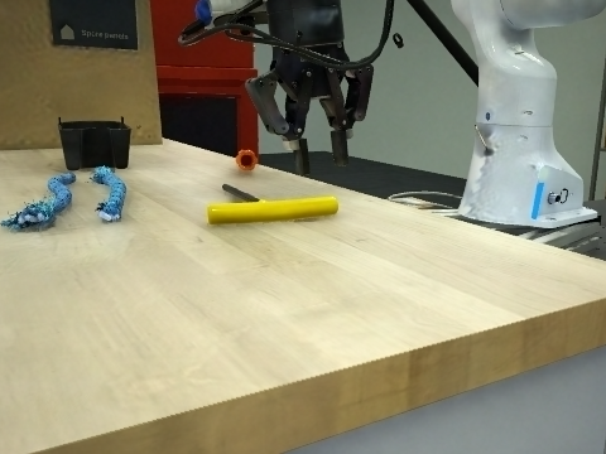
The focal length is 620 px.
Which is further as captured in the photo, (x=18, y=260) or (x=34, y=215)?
(x=34, y=215)

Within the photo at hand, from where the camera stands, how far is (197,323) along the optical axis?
0.341 meters

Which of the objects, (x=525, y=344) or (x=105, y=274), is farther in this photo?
(x=105, y=274)

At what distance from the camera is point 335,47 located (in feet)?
2.047

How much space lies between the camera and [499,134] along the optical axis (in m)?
0.877

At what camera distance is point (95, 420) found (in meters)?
0.245

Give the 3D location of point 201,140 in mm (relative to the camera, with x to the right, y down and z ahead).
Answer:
(-318, -271, 1953)

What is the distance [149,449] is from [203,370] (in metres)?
0.047

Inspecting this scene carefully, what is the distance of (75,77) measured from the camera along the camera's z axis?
1.150 metres

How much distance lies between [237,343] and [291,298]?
0.238 ft

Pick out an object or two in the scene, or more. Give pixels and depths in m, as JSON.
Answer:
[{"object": "blue rope", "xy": [35, 211], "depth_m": 0.553}, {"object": "black bin", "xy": [86, 139], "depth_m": 0.893}]

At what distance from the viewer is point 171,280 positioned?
1.357 ft

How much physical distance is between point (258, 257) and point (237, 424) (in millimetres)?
211

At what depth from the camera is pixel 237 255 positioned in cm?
47.4

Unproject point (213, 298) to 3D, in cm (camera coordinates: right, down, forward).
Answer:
(-5.4, 4.4, 38.1)

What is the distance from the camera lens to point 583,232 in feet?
3.019

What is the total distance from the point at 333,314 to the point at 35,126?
952mm

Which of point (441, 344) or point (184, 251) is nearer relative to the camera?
point (441, 344)
